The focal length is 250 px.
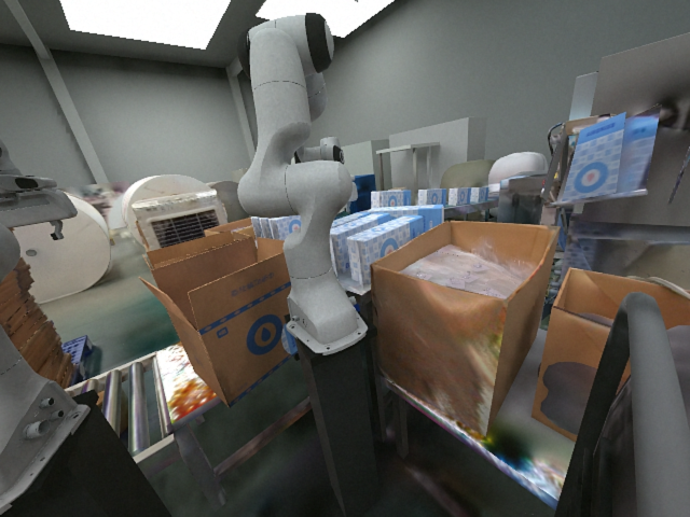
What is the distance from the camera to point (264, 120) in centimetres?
48.4

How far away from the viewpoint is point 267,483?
102.5 cm

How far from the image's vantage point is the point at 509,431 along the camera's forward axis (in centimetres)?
67.4

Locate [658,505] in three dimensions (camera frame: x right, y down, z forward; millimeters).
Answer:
(150, 118, 119)

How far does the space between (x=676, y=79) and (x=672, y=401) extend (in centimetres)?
118.7

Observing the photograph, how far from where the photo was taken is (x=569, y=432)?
24.86 inches

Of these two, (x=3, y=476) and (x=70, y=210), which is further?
(x=70, y=210)

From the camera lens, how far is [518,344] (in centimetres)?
66.0

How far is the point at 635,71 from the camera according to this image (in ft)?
2.65

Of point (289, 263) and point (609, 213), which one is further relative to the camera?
point (609, 213)

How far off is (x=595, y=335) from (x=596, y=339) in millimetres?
10

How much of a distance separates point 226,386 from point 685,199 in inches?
63.87

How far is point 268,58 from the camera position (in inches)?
18.00

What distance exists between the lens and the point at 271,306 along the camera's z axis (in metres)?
0.90

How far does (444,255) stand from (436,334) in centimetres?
43.0

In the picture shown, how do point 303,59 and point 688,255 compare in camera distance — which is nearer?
point 303,59

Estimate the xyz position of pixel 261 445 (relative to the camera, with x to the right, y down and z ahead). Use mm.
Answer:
(-345, 773, 1027)
